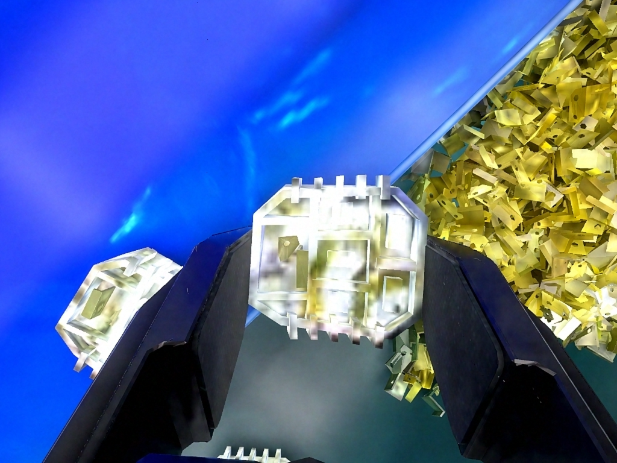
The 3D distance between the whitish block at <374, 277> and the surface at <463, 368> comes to 3.2 centimeters.
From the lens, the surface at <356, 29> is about 11.9 centimeters away.
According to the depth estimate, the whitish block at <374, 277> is 9.3 centimeters from the camera.
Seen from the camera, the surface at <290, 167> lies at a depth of 12.2 centimeters.
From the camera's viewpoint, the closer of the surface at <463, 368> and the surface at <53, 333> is the surface at <463, 368>.
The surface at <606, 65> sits 12.6 centimeters from the camera.
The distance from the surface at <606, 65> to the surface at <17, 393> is 24.4 centimeters.
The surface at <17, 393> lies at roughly 12.9 centimeters from the camera.
